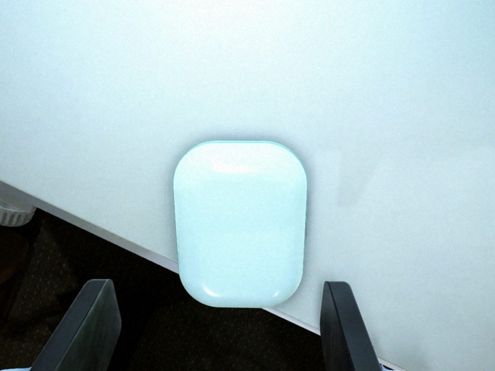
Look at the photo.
**Question:** lateral offset of pixel (486, 175) from the end effector's fingertips. I need it in inches.
**Answer:** It's 3.8 in right.

**Question:** lateral offset of pixel (462, 179) from the end effector's fingertips. I need it in inches.
**Answer:** It's 3.5 in right.

**Question:** lateral offset of pixel (98, 71) from the end effector's fingertips. I need it in inches.
**Answer:** It's 1.7 in left.

**Question:** At what distance from the camera does pixel (462, 179) appear (inches)?
**Answer:** I'd say 4.8 in.

**Question:** Report pixel (98, 71)'s offset above or below the gripper's aim line in the gripper frame. I need it in inches.
**Answer:** Target offset 2.5 in up.

**Question:** Along the approach direction, how far must the gripper still advance to reach pixel (486, 175) (inches)?
**Answer:** About 1.2 in, forward only.

